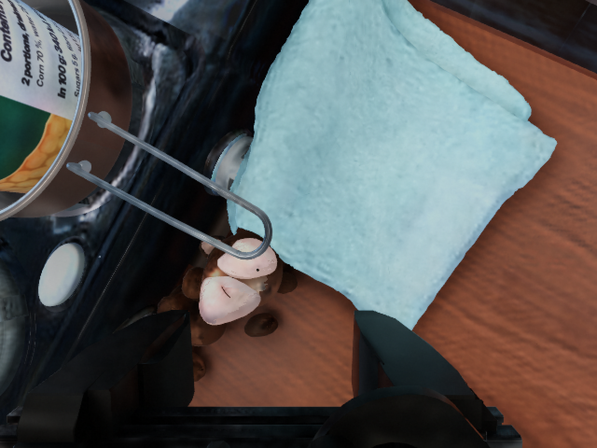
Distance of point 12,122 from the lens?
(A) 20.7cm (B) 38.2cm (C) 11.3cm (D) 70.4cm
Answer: C
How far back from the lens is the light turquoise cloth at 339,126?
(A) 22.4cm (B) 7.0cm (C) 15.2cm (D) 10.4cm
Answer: C
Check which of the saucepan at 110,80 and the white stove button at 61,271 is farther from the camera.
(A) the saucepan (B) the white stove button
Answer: B
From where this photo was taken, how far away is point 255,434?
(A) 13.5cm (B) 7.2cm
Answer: B
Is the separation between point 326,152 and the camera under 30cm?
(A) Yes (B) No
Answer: A
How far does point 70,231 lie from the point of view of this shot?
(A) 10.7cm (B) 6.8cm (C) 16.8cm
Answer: C
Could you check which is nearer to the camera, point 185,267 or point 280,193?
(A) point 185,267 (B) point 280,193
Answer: B
